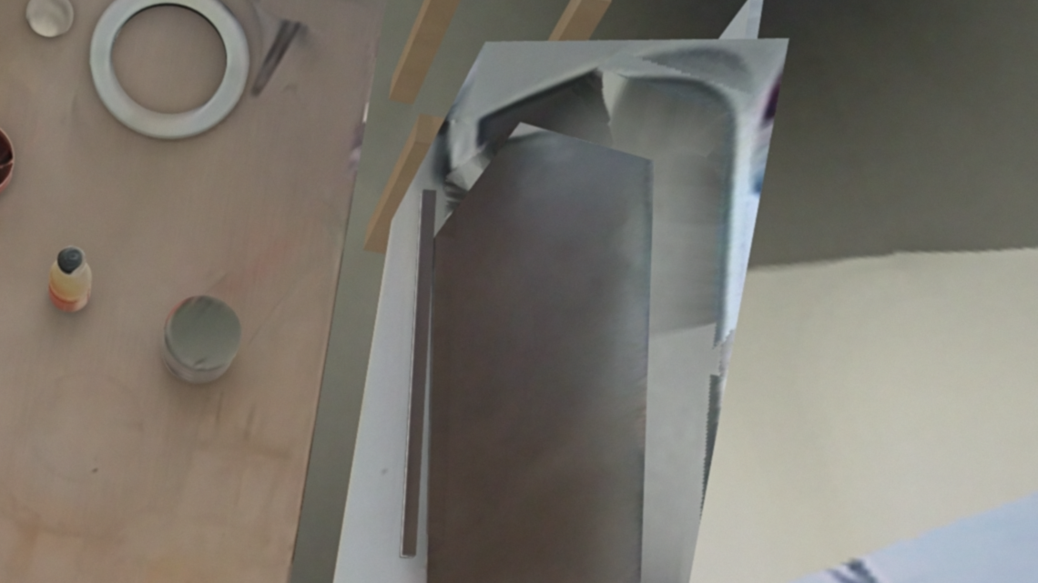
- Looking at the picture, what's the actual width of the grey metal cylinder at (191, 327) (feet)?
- Approximately 0.3 ft.
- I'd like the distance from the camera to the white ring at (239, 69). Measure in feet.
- Approximately 15.1 ft.
